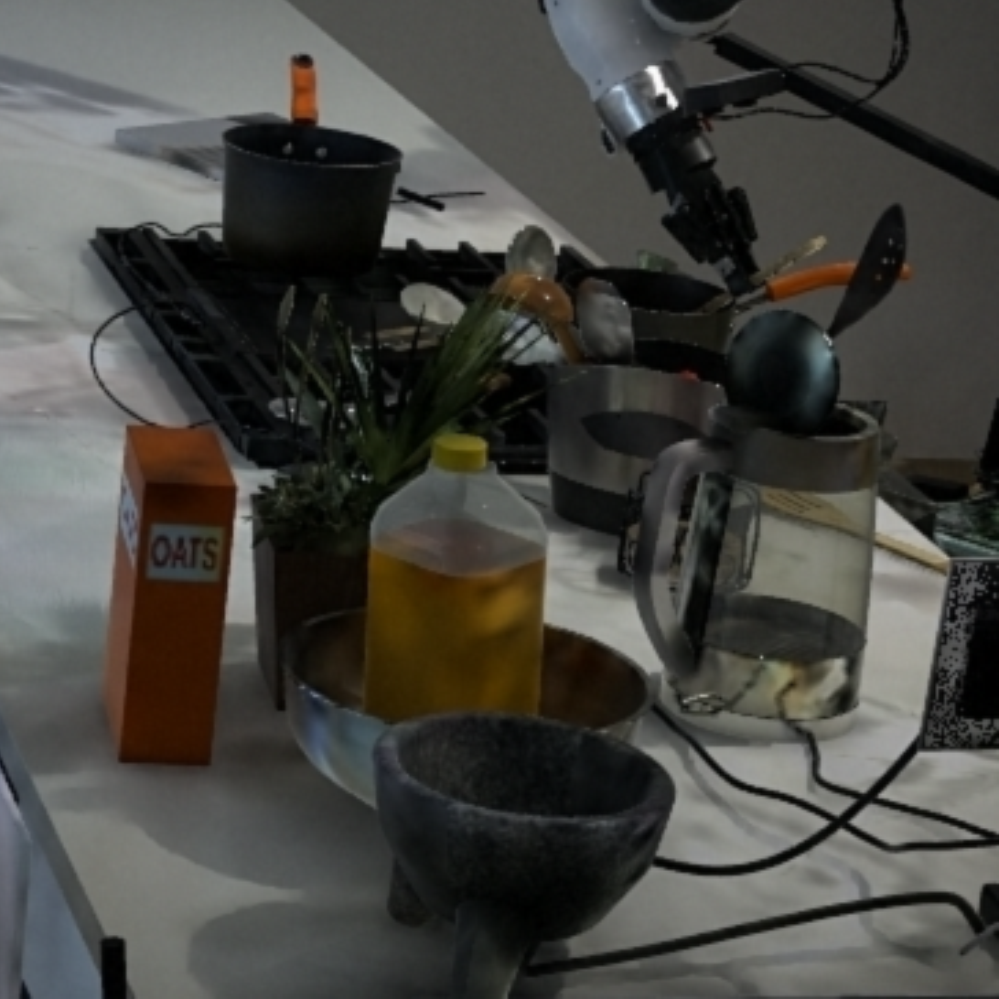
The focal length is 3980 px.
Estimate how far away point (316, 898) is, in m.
2.680
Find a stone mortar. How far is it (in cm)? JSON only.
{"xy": [555, 824], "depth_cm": 252.1}
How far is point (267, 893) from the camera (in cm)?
268.1
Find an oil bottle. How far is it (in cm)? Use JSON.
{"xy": [445, 646], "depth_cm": 281.9}
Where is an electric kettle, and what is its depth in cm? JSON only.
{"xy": [783, 448], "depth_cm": 300.6}
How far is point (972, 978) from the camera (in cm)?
266.2
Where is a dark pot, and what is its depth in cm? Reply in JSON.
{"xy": [292, 223], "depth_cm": 413.5}
